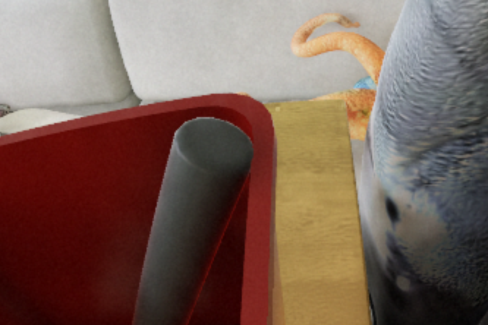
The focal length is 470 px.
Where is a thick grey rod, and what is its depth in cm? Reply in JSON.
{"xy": [186, 237], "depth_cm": 9.1}
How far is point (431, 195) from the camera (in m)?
0.250
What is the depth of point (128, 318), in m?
0.166
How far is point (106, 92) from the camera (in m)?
1.187
